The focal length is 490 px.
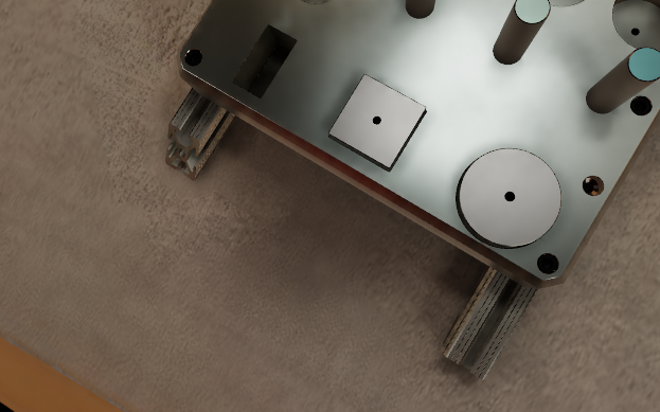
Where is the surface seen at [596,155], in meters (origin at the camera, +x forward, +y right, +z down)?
(0.251, 0.136, -0.026)

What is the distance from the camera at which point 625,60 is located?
213 millimetres

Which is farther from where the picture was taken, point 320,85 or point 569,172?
point 320,85

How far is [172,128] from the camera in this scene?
32.3cm

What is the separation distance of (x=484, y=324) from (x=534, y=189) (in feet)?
0.299

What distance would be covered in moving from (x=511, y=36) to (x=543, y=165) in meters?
0.066

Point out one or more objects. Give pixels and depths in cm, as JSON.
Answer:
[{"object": "silver square metal block", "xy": [385, 137], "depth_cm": 25.7}, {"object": "silver round metal block", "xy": [493, 204], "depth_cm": 24.9}]

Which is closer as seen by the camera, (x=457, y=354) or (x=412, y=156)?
(x=412, y=156)

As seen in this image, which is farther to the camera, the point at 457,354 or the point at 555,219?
the point at 457,354

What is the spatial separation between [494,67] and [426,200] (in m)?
0.080

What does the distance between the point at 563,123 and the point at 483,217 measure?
65 millimetres

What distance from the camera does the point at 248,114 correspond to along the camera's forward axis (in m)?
0.279

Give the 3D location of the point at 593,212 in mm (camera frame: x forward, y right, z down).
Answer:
(248, 133, 3)

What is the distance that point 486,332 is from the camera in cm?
29.1

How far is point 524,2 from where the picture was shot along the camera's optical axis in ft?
0.719

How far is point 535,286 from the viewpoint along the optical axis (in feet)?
0.824

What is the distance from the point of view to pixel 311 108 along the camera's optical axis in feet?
0.890

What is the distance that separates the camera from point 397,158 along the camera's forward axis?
263mm
